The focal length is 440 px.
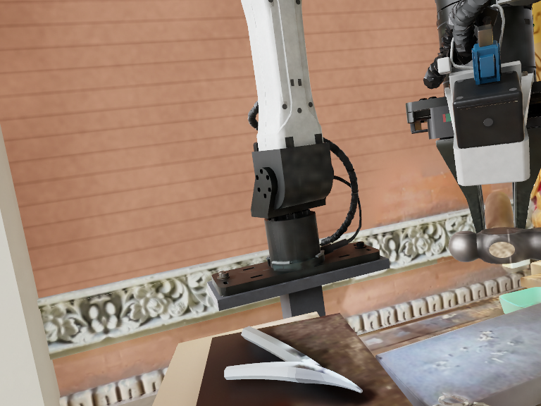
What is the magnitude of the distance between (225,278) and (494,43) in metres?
0.385

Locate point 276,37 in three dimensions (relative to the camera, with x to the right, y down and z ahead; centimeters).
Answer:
(0.7, -17.1, 46.0)

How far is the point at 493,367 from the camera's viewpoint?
0.854 feet

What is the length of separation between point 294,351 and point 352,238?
31.5 cm

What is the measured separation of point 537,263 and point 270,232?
28.5 centimetres

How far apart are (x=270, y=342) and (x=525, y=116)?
191 millimetres

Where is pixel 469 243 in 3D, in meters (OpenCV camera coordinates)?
(0.122, 0.025, 0.265)

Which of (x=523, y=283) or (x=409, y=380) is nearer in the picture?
(x=409, y=380)

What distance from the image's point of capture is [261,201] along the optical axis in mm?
499

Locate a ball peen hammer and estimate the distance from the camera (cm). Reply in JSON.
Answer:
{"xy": [520, 242], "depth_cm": 25.0}

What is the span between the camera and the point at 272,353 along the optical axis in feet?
0.900

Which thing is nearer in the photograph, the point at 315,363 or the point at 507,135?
the point at 507,135

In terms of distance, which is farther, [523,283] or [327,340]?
[523,283]

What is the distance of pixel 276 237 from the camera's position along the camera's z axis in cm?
51.0

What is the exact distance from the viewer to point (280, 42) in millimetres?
463

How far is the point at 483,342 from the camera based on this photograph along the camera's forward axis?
11.47 inches

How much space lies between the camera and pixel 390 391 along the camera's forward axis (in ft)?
0.718

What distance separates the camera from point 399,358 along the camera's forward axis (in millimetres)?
291
